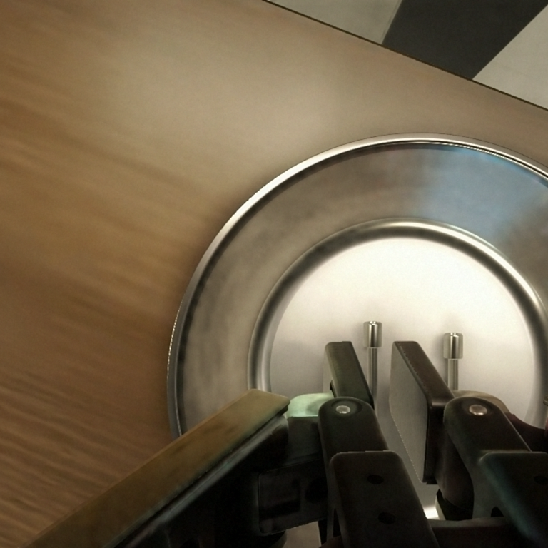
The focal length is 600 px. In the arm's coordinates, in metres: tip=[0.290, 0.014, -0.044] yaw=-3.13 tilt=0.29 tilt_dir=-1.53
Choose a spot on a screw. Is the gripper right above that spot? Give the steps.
Screw: at (373, 332)
Spot straight below the gripper: (362, 360)
Gap right in the picture ~ 0.002 m
Gap up in the picture ~ 0.009 m
Picture right, in the arm's axes = (cos(yaw), sin(yaw)) = (cos(-3.13), sin(-3.13)) = (-1.000, -0.012)
Picture up, in the arm's axes = (-sin(yaw), cos(yaw)) = (0.012, -1.000)
Move = gap right * picture right + gap up * picture up = 0.002 * (-1.000, -0.012) + 0.009 * (0.012, -1.000) = (-0.002, -0.009) m
Target = tip + move = (0.290, 0.014) + (-0.002, -0.009) = (0.288, 0.005) m
Length of the move = sqrt((-0.002)**2 + (-0.009)**2) = 0.009 m
Lined up (within 0.02 m)? 0.009 < 0.02, so yes
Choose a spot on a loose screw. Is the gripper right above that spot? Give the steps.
Loose screw: at (456, 345)
Spot straight below the gripper: (362, 360)
Gap right in the picture ~ 0.027 m
Gap up in the picture ~ 0.005 m
Picture right, in the arm's axes = (cos(yaw), sin(yaw)) = (cos(-3.13), sin(-3.13)) = (-1.000, -0.012)
Picture up, in the arm's axes = (-sin(yaw), cos(yaw)) = (0.012, -1.000)
Move = gap right * picture right + gap up * picture up = 0.027 * (-1.000, -0.012) + 0.005 * (0.012, -1.000) = (-0.027, -0.005) m
Target = tip + move = (0.290, 0.014) + (-0.027, -0.005) = (0.263, 0.009) m
Length of the move = sqrt((-0.027)**2 + (-0.005)**2) = 0.027 m
Lined up (within 0.02 m)? 0.027 >= 0.02, so no
